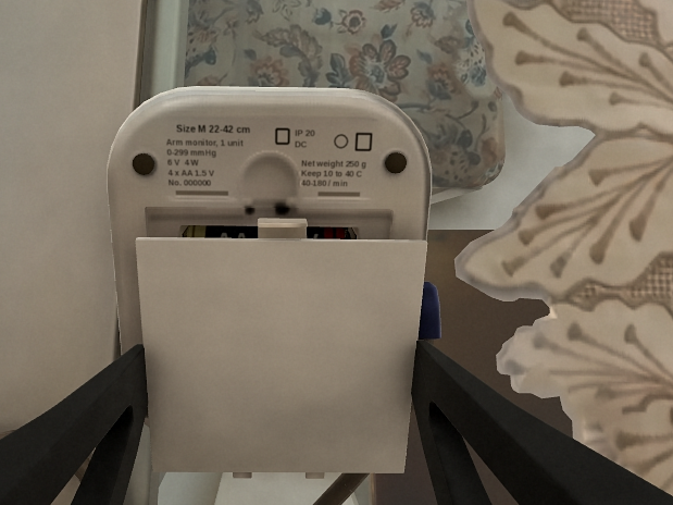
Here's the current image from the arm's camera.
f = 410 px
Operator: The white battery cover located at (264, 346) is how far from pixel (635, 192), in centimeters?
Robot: Approx. 18 centimeters
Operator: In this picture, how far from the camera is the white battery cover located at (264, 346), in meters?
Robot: Approx. 0.11 meters
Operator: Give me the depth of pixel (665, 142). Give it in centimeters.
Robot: Approx. 20 centimeters
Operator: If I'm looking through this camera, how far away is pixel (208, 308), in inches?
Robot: Approx. 4 inches
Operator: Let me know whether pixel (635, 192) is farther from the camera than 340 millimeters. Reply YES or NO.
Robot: NO
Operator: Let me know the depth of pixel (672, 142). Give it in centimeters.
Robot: Approx. 20 centimeters
